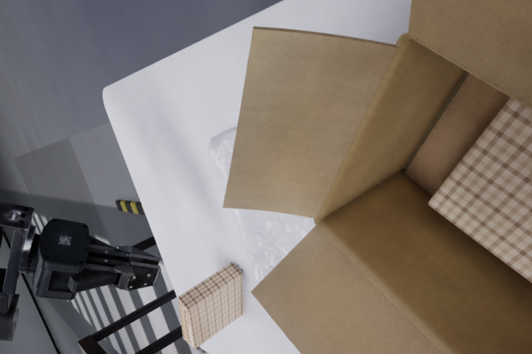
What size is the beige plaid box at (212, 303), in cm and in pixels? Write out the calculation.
Physical span ~ 11.4 cm
Opposite edges: (181, 326), (243, 282)
Apparent span = sqrt((243 - 181)**2 + (326 - 282)**2) = 76 px
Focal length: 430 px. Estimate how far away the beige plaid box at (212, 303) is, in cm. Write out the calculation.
Depth = focal length * physical span / apparent span = 430 * 11.4 / 76 = 64.5 cm
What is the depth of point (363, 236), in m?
0.29
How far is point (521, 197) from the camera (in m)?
0.25
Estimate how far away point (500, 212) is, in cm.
25.9
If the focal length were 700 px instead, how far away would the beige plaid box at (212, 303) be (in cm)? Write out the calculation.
Depth = focal length * physical span / apparent span = 700 * 11.4 / 76 = 105.0 cm
